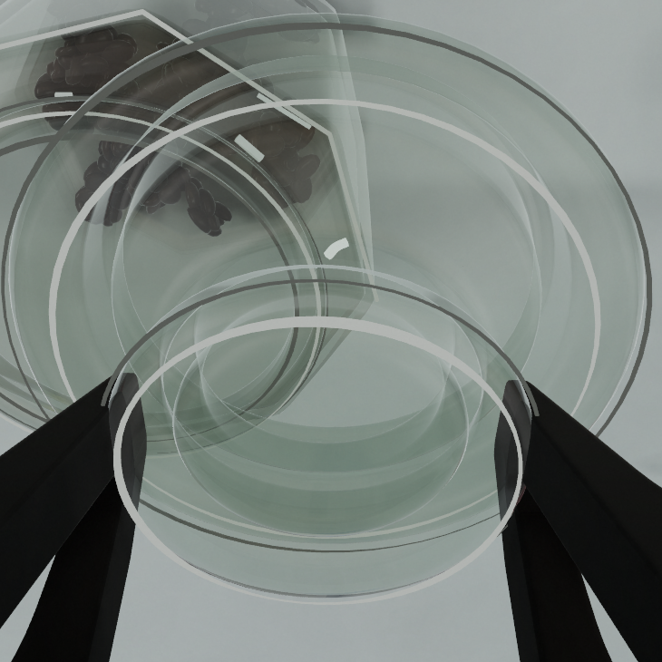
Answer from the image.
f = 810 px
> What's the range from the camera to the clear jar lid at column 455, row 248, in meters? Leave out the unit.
0.106
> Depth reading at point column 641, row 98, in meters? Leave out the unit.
0.280
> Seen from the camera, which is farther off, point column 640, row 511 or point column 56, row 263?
point column 56, row 263
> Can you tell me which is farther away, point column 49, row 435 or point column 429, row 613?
point column 429, row 613
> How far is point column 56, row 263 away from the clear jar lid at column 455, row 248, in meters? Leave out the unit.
0.054
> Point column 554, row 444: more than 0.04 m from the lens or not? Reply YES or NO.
YES
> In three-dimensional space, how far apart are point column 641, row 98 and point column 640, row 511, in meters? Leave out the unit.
0.241
